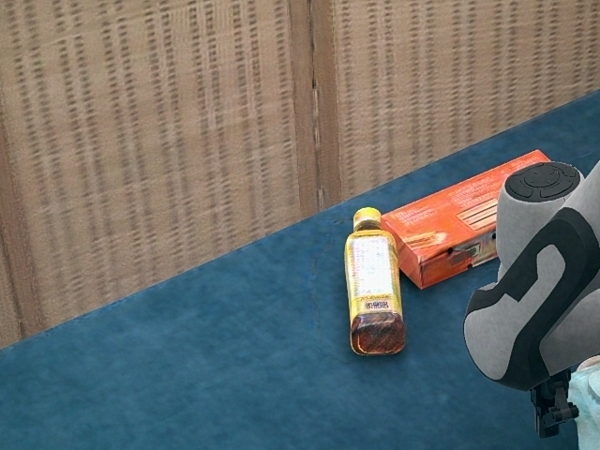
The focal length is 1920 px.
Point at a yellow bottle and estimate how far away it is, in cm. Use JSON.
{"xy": [378, 337], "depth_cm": 214.0}
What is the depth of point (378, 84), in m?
2.944
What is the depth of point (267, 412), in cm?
211.2
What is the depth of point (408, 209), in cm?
227.1
